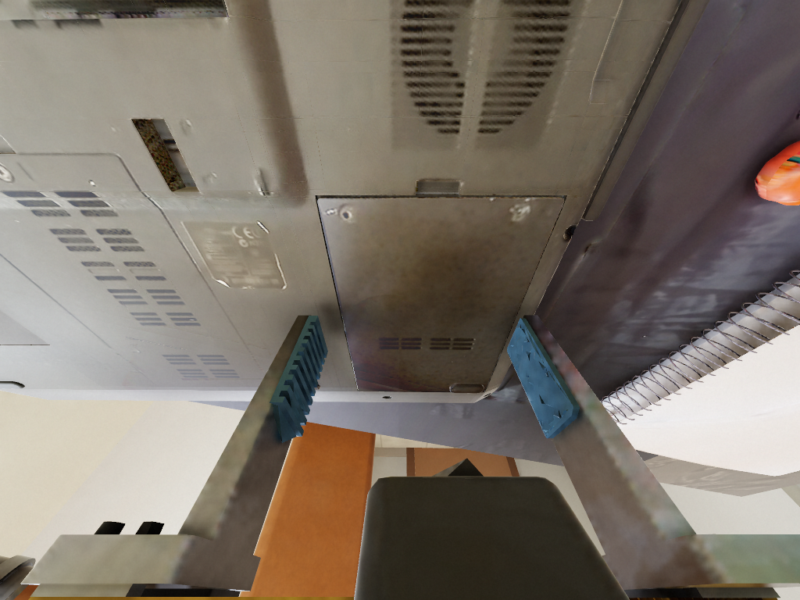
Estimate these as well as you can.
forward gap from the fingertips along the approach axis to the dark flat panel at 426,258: 0.3 inches
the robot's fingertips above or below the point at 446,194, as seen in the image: Below
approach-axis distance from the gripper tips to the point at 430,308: 0.4 inches
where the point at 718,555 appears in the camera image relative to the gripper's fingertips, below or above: Below
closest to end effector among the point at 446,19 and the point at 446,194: The point at 446,194
